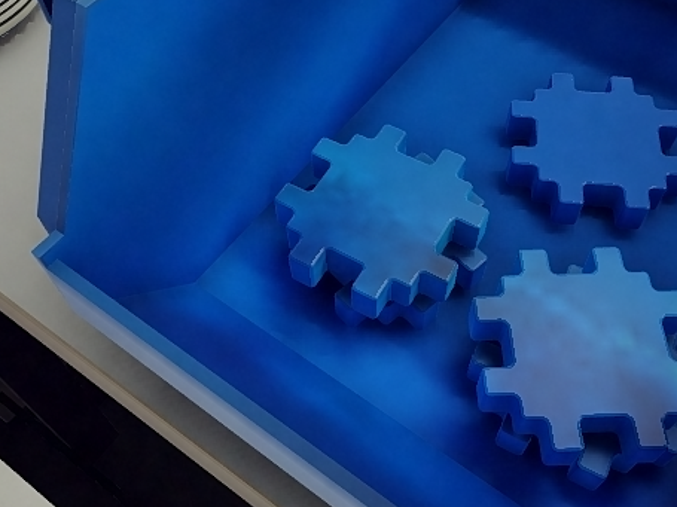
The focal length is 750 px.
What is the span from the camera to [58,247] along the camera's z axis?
0.379 ft

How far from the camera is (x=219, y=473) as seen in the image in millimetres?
147

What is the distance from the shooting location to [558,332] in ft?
0.422

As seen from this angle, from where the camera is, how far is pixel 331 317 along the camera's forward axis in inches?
5.93

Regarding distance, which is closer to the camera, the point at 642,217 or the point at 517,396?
the point at 517,396

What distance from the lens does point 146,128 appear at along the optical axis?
11.8cm

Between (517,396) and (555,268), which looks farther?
(555,268)

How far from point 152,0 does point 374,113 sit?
8.2 cm

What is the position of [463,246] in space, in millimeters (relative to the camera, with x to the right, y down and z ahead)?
(25, -1, 149)

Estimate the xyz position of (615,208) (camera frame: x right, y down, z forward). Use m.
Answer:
(0.059, -0.010, 0.160)

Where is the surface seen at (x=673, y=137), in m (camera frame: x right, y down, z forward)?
(0.075, -0.026, 0.166)

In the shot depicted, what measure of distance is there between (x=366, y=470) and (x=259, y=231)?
62 mm

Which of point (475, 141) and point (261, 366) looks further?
point (475, 141)

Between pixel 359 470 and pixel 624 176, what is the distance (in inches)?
3.35

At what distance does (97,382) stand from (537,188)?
103 mm

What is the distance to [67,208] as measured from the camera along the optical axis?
113 mm

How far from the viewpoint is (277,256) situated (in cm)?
15.9

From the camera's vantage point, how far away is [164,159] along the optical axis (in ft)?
0.414

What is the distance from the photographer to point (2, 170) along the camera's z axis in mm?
177

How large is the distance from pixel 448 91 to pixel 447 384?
0.249 ft

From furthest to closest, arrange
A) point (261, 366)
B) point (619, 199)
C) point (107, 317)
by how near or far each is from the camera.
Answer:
point (619, 199) > point (261, 366) > point (107, 317)

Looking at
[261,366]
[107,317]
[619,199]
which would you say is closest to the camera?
[107,317]

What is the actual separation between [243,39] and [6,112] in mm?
89
